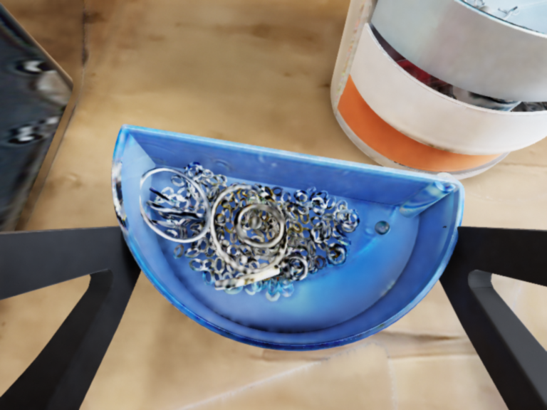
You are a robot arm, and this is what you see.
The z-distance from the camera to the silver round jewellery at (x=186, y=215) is 94 mm.
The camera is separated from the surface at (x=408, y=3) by 89 mm.
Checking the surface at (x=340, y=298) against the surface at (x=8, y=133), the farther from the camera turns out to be the surface at (x=8, y=133).
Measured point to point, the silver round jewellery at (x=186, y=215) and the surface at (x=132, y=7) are 171 mm apart.
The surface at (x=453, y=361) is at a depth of 122 mm.
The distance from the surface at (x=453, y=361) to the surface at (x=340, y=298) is 69 mm.
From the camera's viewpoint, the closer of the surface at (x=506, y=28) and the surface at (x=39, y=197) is the surface at (x=506, y=28).
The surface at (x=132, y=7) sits 189 mm from the camera.
